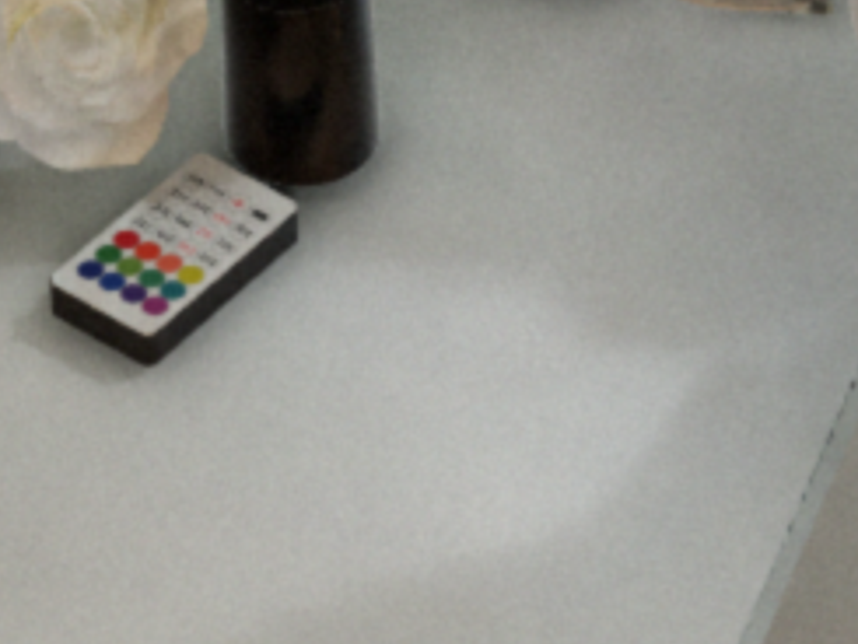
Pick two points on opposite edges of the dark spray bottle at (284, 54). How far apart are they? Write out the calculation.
Physical size ≈ 5.1 cm
Edges: (220, 54), (378, 54)
Size in pixels = 378 - 220 = 158 px
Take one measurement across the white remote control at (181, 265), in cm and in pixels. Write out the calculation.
Physical size ≈ 4.5 cm
Edges: (132, 210), (220, 310)
Size in pixels = sqrt((220 - 132)^2 + (310 - 210)^2) = 133 px
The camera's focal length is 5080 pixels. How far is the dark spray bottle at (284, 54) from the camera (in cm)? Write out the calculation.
Depth = focal length * physical size / size in pixels = 5080 * 5.1 / 158 = 164.0 cm
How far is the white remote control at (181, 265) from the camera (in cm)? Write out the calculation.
Depth = focal length * physical size / size in pixels = 5080 * 4.5 / 133 = 171.9 cm
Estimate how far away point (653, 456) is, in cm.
162.2
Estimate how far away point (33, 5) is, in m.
1.542
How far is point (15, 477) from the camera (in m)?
1.588
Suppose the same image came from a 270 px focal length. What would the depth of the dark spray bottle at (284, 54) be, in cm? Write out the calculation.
Depth = focal length * physical size / size in pixels = 270 * 5.1 / 158 = 8.7 cm
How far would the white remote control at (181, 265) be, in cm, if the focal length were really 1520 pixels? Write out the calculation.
Depth = focal length * physical size / size in pixels = 1520 * 4.5 / 133 = 51.4 cm
